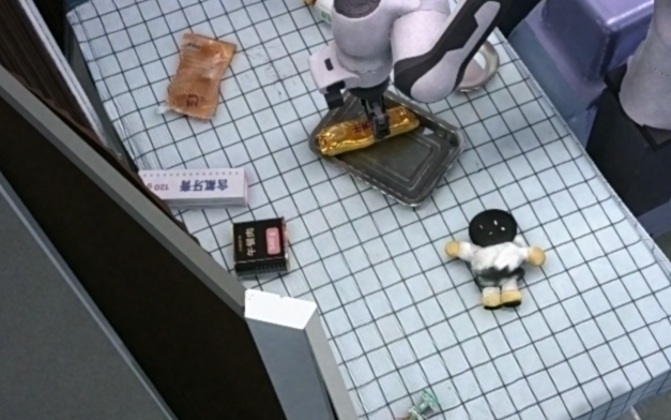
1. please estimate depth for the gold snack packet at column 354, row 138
~1.80 m
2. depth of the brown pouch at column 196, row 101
~1.90 m
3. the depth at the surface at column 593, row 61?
~2.01 m
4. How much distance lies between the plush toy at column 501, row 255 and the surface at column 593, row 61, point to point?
~0.55 m
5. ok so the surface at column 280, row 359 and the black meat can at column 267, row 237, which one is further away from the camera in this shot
the black meat can at column 267, row 237
